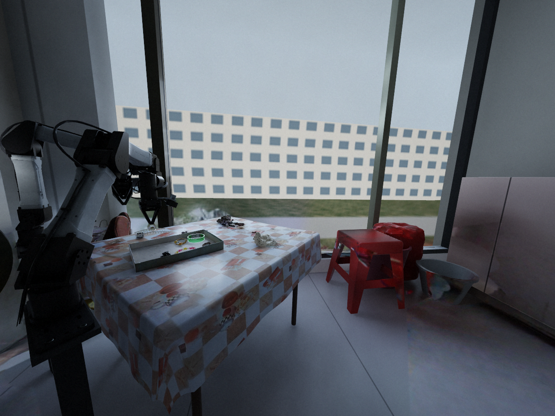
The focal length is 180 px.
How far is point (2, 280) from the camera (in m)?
0.829
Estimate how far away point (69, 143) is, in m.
0.710
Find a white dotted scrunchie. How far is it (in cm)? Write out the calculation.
Pixel: (258, 238)
Edges: (253, 237), (277, 243)
Apparent size = sqrt((277 - 253)^2 + (243 - 237)^2) = 25 px
Real size ≈ 10.9 cm
Depth = focal length * real size / apparent size = 180 * 10.9 / 25 = 78.5 cm
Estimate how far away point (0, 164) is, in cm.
102.1
